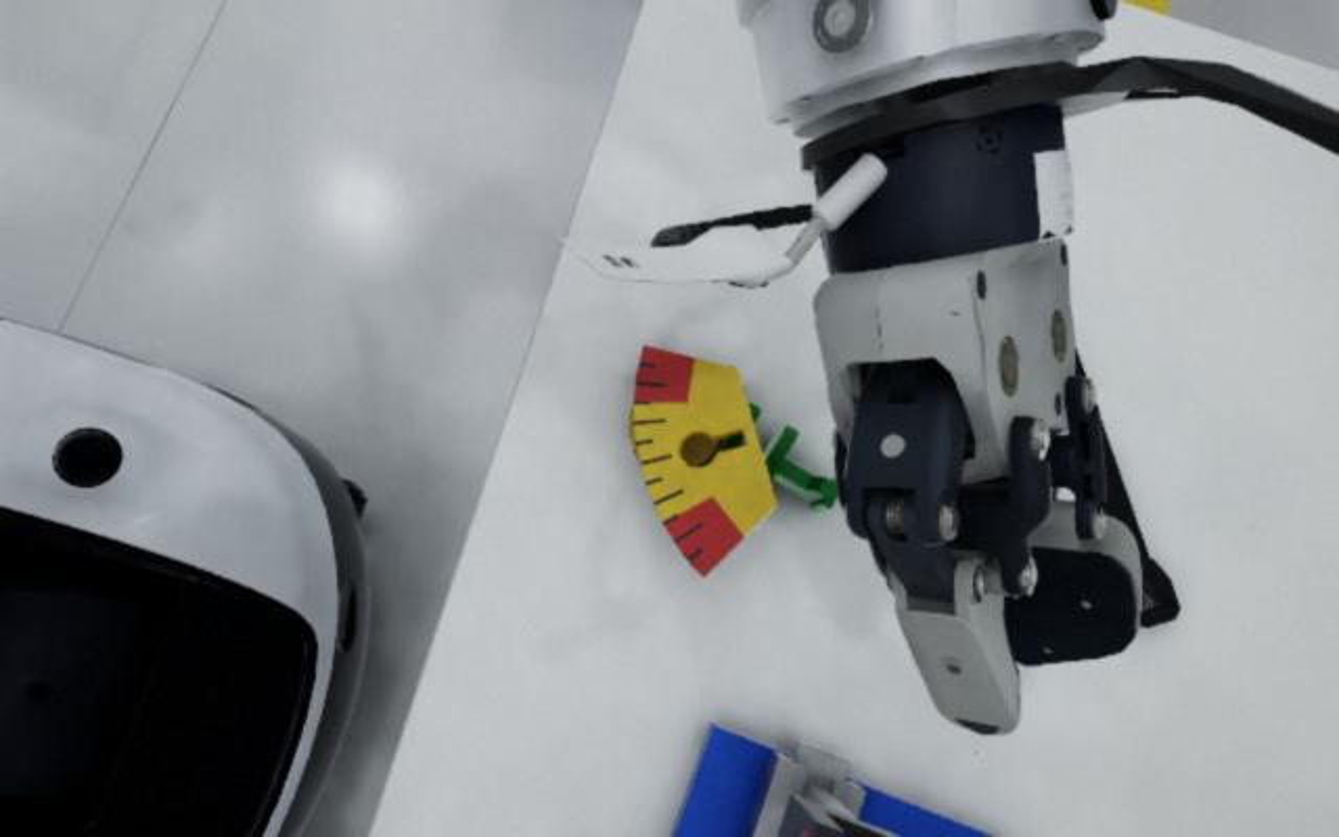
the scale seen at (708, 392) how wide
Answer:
approximately 4.7 centimeters
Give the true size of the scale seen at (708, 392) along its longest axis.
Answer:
approximately 8.6 centimeters
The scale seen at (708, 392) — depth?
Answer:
approximately 31.8 centimeters
